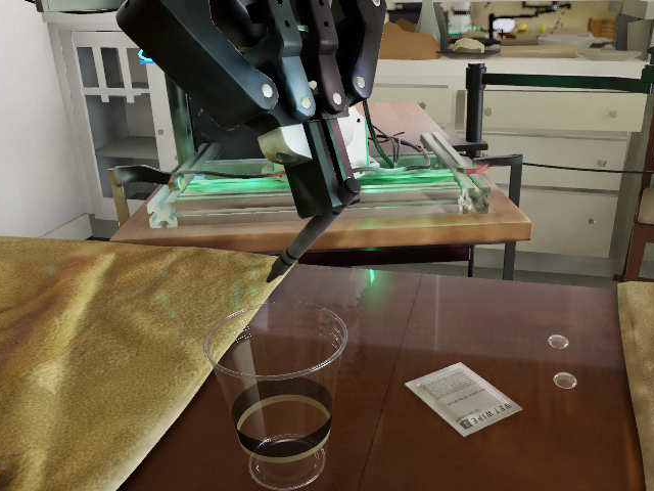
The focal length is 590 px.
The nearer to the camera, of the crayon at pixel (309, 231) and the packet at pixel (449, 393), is the crayon.
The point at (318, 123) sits 243 mm from the camera.
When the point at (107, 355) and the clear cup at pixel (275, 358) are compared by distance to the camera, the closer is the clear cup at pixel (275, 358).
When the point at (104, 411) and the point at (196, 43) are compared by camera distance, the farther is the point at (104, 411).
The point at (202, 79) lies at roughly 218 mm from the camera.
